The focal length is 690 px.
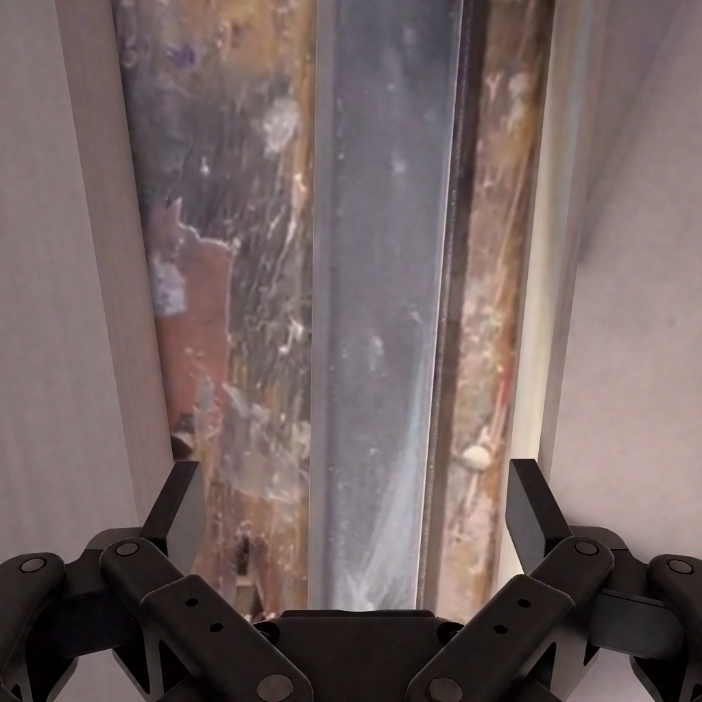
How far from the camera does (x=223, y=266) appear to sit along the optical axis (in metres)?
0.264

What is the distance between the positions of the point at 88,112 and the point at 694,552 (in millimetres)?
242

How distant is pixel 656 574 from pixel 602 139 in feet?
0.373

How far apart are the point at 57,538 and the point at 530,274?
19.8 centimetres

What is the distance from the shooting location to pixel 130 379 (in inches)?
9.51

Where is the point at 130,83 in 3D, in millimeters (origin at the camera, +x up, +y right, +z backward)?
(94, -78, -243)

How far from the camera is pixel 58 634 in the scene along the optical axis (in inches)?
5.66

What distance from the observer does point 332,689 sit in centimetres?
11.6

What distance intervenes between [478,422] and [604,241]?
0.109 m

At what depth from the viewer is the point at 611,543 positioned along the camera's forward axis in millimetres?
159

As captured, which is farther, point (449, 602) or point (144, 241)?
point (449, 602)

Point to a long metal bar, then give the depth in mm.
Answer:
[368, 183], 249 mm

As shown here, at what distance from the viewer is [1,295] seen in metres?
0.218

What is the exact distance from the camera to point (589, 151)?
0.623 ft

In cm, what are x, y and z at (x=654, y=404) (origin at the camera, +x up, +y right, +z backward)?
(-1.7, 9.4, -21.3)

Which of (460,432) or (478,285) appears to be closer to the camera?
(478,285)

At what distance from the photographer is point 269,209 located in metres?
0.257

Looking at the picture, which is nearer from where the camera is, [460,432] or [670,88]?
[670,88]
